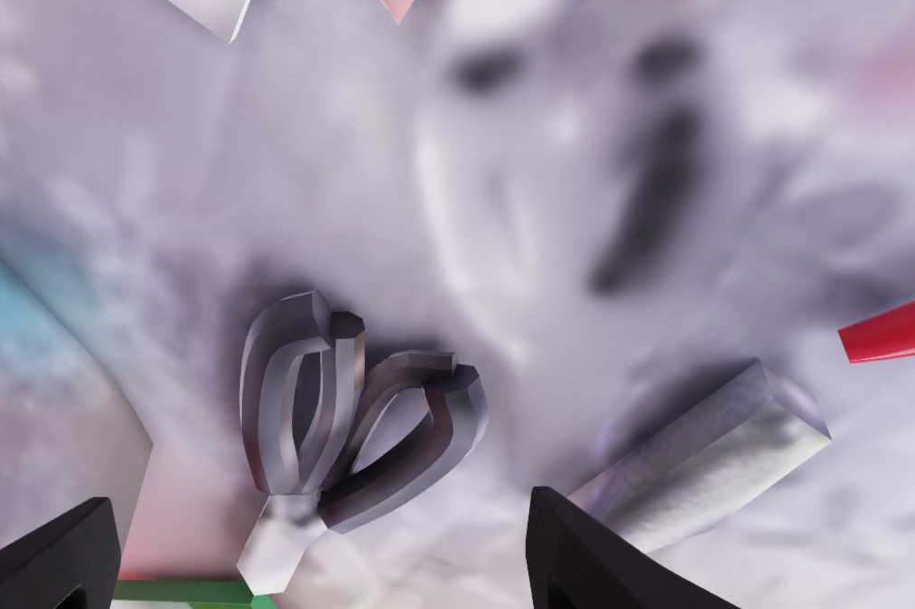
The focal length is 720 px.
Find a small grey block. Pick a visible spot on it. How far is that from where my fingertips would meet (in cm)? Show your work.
Where the fingertips would meet: at (320, 522), depth ≈ 12.2 cm
Small grey block: at (682, 462), depth ≈ 15.9 cm
Ahead = object depth - fingertip depth = 15.9 - 12.2 = 3.7 cm
Right of the fingertips ≈ 7.8 cm
Down from the fingertips ≈ -0.3 cm
Total distance = sqrt(ahead^2 + right^2 + down^2) = sqrt(3.7^2 + 7.8^2 + (-0.3)^2) = 8.6 cm
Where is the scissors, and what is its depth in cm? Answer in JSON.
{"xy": [297, 507], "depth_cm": 20.0}
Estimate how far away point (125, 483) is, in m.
0.19
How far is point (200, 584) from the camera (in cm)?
25.3
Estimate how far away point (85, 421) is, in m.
0.18
